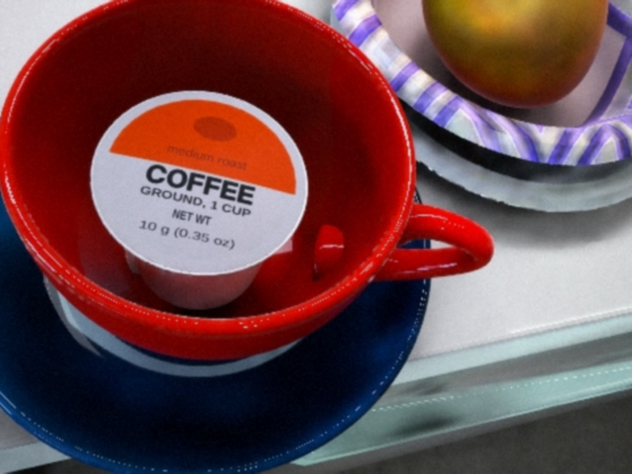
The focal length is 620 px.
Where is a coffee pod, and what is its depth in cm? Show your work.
Pixel: (179, 212)
Edges: (122, 114), (267, 259)
Apparent span = sqrt((267 - 122)^2 + (259 - 114)^2) = 205 px
True span: about 5.0 cm
Distance = focal length * true span / apparent span = 620 * 5.0 / 205 = 15.1 cm
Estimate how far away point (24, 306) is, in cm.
17.0
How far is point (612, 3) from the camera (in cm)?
26.3
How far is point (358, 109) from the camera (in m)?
0.165
